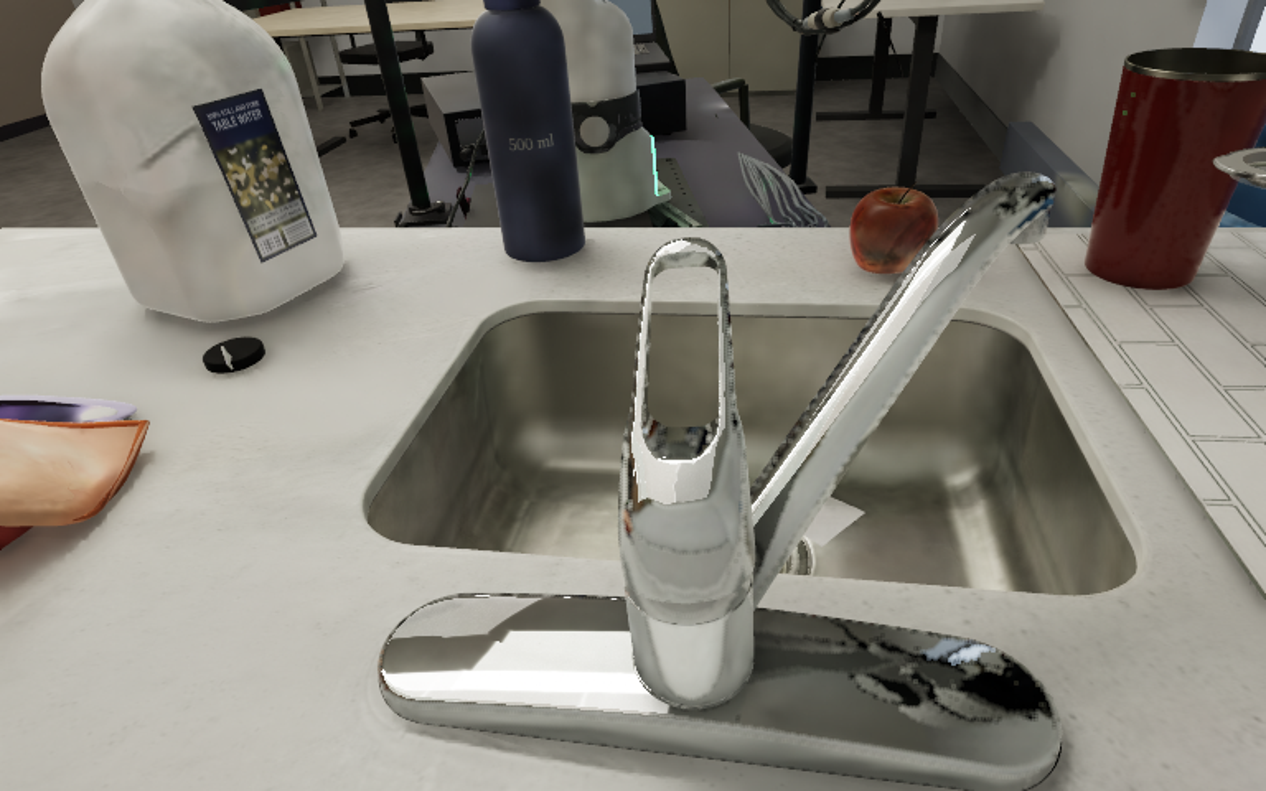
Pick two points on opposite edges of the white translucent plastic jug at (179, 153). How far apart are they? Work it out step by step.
Actual size ≈ 17.0 cm
Edge pixels: (86, 198), (301, 97)
Size in the image = sqrt((301 - 86)^2 + (198 - 97)^2) = 238 px
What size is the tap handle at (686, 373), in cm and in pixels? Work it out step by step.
Actual size ≈ 13.8 cm
Edge pixels: (686, 237), (686, 624)
Size in the image = 624 - 237 = 387 px
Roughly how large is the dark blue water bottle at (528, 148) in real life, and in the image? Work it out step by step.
Actual size ≈ 19.0 cm
Edge pixels: (513, 10), (541, 261)
Size in the image = sqrt((541 - 513)^2 + (261 - 10)^2) = 253 px
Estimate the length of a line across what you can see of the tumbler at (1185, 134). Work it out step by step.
Actual size ≈ 16.1 cm
Edge pixels: (1155, 289), (1203, 47)
Size in the image = sqrt((1203 - 1155)^2 + (289 - 47)^2) = 247 px
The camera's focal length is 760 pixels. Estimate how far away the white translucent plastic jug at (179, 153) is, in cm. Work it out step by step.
Distance from the camera = focal length * actual size / size in the image = 760 * 17.0 / 238 = 54.3 cm
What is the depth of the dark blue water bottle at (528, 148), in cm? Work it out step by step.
Distance from the camera = focal length * actual size / size in the image = 760 * 19.0 / 253 = 57.1 cm
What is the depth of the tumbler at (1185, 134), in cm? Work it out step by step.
Distance from the camera = focal length * actual size / size in the image = 760 * 16.1 / 247 = 49.5 cm
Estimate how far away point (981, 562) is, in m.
0.526
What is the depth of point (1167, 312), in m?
0.497
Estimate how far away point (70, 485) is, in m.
0.396
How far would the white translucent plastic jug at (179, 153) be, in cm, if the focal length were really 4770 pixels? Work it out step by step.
Distance from the camera = focal length * actual size / size in the image = 4770 * 17.0 / 238 = 340.7 cm
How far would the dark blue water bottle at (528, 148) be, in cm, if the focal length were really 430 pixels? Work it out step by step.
Distance from the camera = focal length * actual size / size in the image = 430 * 19.0 / 253 = 32.3 cm
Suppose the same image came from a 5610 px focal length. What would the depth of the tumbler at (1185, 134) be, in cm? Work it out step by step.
Distance from the camera = focal length * actual size / size in the image = 5610 * 16.1 / 247 = 365.7 cm
